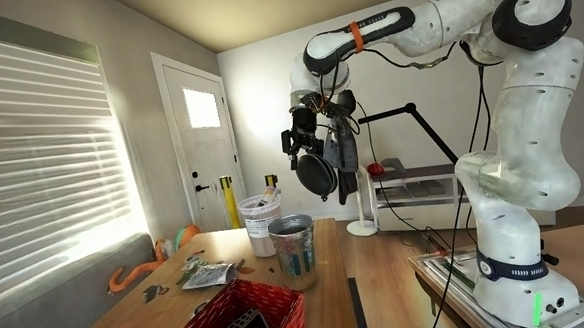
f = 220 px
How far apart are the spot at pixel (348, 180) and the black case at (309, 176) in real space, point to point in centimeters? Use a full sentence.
The real-world distance between the spot at pixel (348, 180) and the black case at (309, 176) is approximately 202.6 cm.
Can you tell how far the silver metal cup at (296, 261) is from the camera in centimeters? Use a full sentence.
The silver metal cup at (296, 261) is at a depth of 41.1 cm.
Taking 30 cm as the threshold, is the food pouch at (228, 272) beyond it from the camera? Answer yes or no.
Yes.
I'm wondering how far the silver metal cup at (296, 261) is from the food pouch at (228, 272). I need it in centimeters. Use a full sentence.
The actual distance between the food pouch at (228, 272) and the silver metal cup at (296, 261) is close to 19.4 cm.
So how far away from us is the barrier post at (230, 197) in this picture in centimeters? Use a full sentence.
The picture puts the barrier post at (230, 197) at a depth of 182.9 cm.
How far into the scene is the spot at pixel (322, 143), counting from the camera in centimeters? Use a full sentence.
Seen from the camera, the spot at pixel (322, 143) lies at a depth of 65.3 cm.
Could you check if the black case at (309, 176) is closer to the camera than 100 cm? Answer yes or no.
Yes.
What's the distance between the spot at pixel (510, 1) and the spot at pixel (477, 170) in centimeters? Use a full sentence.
The straight-line distance between the spot at pixel (510, 1) and the spot at pixel (477, 170) is 34.4 cm.
